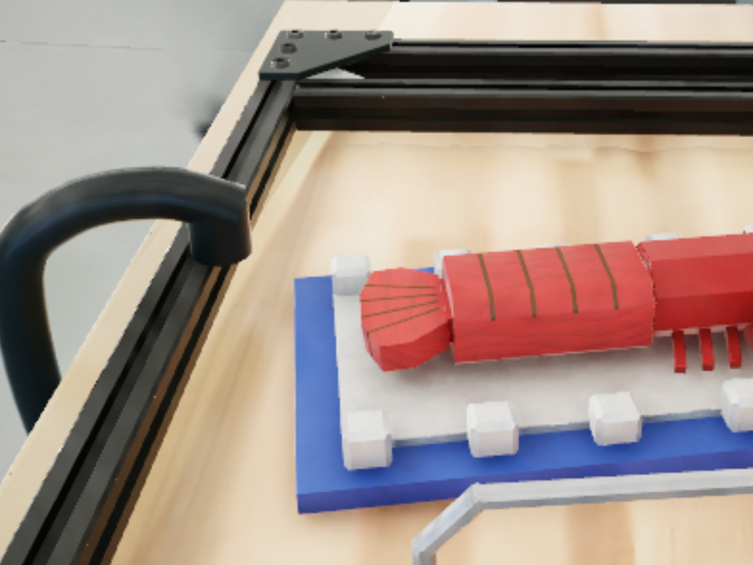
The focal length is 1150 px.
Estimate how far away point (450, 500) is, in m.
0.33
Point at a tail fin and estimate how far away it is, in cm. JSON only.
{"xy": [421, 304], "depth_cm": 36.8}
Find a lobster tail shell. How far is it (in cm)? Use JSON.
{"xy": [529, 294], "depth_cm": 35.8}
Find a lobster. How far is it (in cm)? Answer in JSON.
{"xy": [717, 271], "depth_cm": 36.8}
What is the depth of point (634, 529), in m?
0.32
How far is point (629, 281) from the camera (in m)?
0.36
